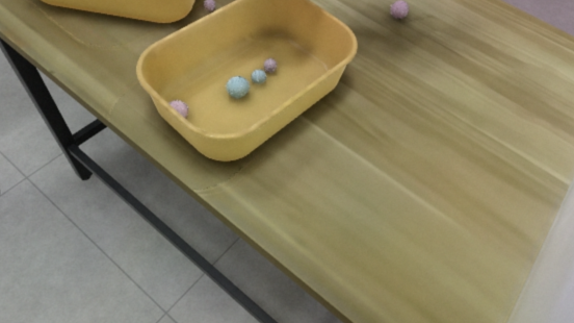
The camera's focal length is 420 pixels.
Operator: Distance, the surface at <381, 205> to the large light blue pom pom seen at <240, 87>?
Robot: 0.217 metres
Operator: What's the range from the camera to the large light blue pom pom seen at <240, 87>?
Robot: 0.510 metres
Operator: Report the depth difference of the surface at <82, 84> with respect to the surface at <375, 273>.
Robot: 0.096 metres
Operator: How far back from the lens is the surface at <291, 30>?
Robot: 0.592 metres
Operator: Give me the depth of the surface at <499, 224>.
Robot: 0.469 metres
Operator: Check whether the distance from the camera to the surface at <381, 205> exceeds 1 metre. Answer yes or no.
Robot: No
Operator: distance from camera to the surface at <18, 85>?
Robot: 1.440 metres
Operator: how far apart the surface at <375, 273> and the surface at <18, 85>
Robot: 1.479 metres
